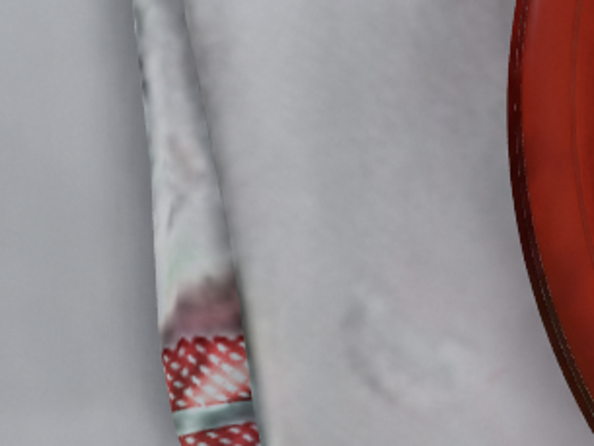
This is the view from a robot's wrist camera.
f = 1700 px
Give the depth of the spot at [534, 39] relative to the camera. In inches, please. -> 7.9 inches or so.
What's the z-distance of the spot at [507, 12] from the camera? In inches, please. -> Close to 10.2 inches.
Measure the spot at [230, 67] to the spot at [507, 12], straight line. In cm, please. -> Close to 4.4 centimeters.
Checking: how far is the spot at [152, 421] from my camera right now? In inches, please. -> Maybe 10.6 inches.
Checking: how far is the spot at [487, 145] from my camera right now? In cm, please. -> Roughly 25.6 centimeters from the viewpoint.
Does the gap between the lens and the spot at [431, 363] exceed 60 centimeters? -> no
